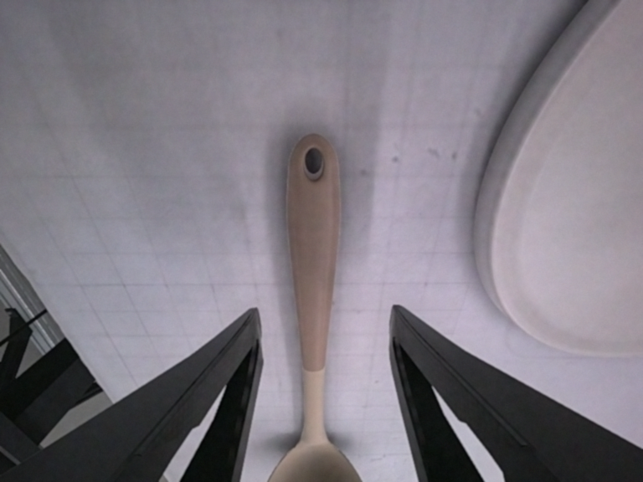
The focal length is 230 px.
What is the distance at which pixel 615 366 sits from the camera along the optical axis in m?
0.163

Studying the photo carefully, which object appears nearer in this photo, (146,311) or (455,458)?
(455,458)

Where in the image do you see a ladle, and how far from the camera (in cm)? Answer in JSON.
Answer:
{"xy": [329, 465], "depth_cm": 20.8}

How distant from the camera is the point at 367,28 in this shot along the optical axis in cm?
8.1

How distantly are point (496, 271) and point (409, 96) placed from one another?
0.290 feet

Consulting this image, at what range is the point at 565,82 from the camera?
7.8 cm

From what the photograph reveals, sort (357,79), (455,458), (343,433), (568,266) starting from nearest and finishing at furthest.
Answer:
(455,458) → (357,79) → (568,266) → (343,433)

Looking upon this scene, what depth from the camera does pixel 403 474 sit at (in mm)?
237

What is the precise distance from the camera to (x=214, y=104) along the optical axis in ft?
0.297

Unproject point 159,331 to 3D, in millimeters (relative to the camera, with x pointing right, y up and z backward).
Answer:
(-101, -56, -145)

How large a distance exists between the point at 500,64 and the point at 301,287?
117mm

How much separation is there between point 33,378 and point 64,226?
10.06 inches

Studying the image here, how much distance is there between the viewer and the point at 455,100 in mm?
91

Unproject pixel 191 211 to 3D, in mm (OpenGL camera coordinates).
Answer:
(-61, 14, -110)

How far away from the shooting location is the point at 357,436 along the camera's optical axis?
0.203 meters

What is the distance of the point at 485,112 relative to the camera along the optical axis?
0.093m

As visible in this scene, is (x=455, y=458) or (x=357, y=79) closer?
(x=455, y=458)

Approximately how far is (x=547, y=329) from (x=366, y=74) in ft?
0.532
